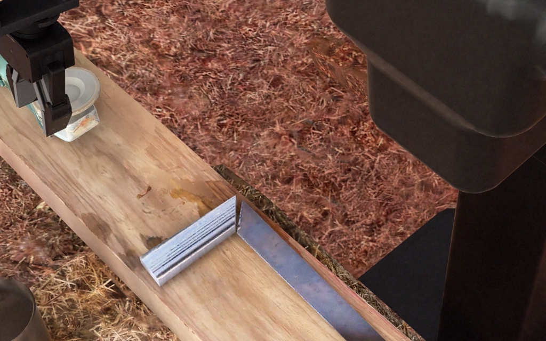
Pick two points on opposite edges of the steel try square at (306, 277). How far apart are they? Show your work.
Actual size ~ 3.5 cm
Opposite edges: (294, 290), (314, 270)
Apparent size = sqrt((314 - 294)**2 + (290 - 270)**2) = 28 px
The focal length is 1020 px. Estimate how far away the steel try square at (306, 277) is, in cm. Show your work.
Distance from the camera = focal length * actual size / apparent size = 1020 * 3.5 / 28 = 127.5 cm
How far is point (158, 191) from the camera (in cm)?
129.3
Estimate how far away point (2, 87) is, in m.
1.420
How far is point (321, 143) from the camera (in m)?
2.403
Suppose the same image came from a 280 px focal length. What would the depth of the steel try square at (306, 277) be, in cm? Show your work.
Distance from the camera = focal length * actual size / apparent size = 280 * 3.5 / 28 = 35.0 cm
